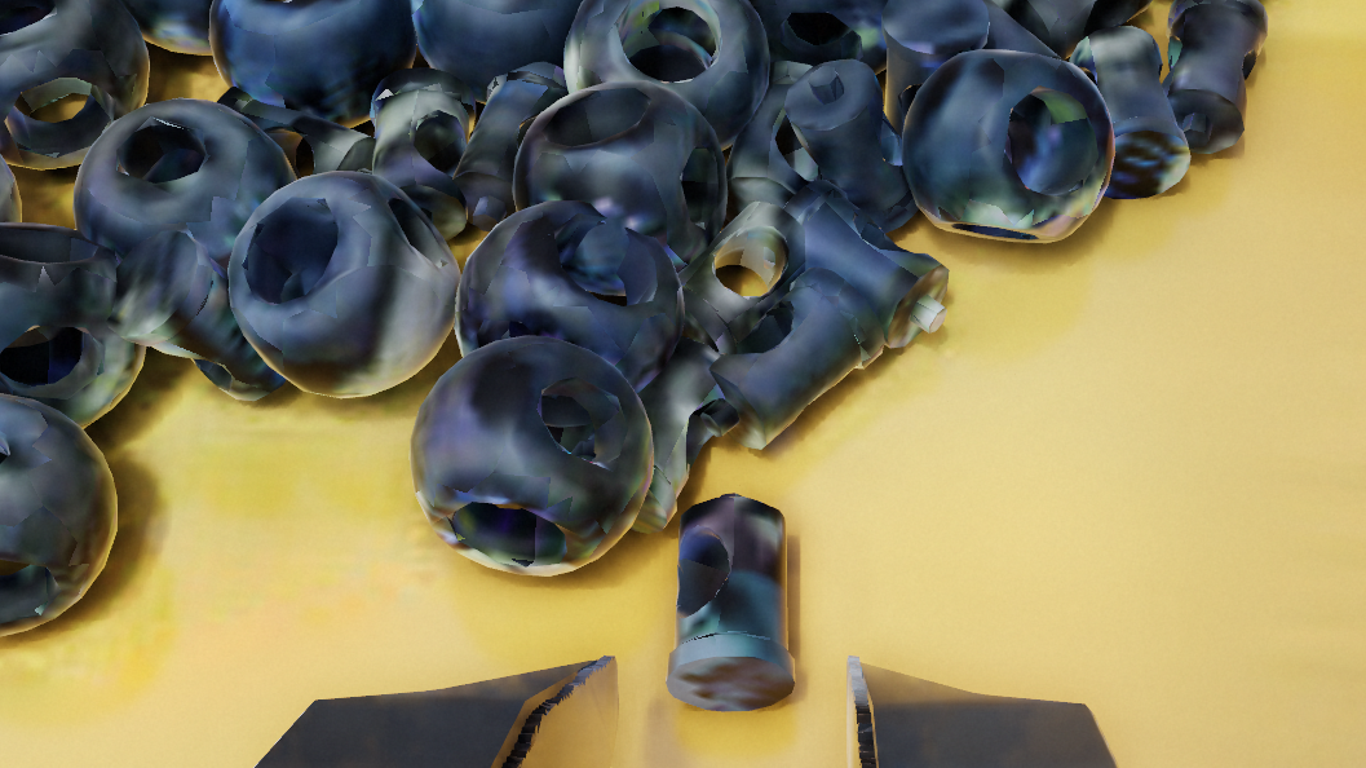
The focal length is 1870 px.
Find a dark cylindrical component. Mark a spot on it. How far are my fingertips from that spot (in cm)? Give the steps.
Where the fingertips would meet: at (733, 690), depth ≈ 13.0 cm
Dark cylindrical component: at (743, 563), depth ≈ 13.7 cm
Ahead = object depth − fingertip depth = 13.7 − 13.0 = 0.7 cm
Right of the fingertips ≈ 0.0 cm
Down from the fingertips ≈ -0.8 cm
Distance = √(ahead² + right² + down²) = √(0.7² + 0.0² + (-0.8)²) = 1.1 cm
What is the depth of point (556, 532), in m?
0.14
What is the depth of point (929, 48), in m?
0.16
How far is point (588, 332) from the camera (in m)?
0.14
